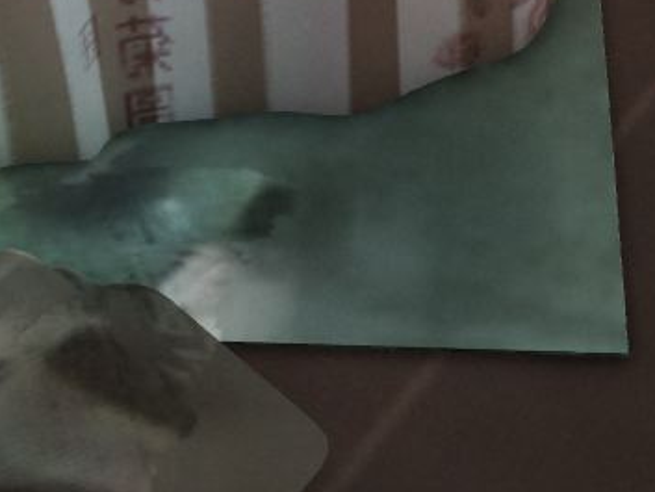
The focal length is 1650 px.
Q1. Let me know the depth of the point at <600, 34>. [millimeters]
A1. The point at <600, 34> sits about 854 millimetres away.

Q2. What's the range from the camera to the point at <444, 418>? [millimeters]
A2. 679 millimetres.

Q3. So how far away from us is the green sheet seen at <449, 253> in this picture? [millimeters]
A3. Its depth is about 743 millimetres.

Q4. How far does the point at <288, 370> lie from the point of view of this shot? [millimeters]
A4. It's roughly 700 millimetres from the lens.

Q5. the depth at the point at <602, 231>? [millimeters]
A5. About 750 millimetres from the camera.

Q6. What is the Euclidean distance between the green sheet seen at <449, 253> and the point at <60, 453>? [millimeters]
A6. Close to 199 millimetres.

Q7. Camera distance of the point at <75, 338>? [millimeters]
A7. The camera is 701 millimetres from the point at <75, 338>.

